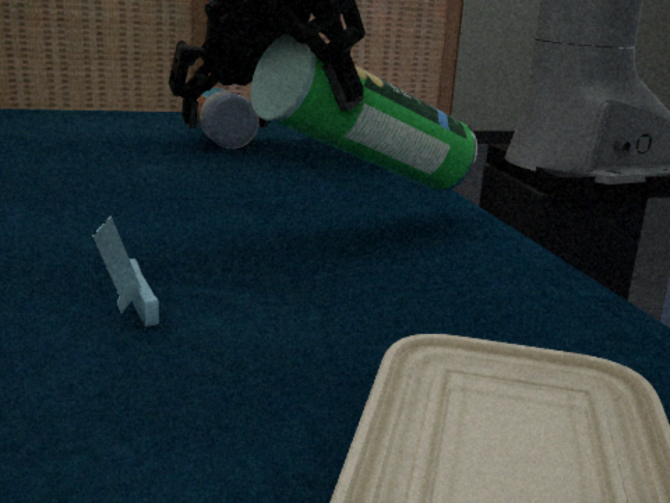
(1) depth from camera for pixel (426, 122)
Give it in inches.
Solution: 26.0 in
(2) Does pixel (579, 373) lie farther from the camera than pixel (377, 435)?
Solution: Yes
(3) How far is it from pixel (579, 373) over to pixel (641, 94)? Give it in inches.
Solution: 23.9 in
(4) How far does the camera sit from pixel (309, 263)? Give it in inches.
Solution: 24.1 in
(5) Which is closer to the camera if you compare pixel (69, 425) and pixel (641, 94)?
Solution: Pixel (69, 425)
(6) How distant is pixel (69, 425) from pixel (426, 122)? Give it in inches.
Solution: 15.5 in
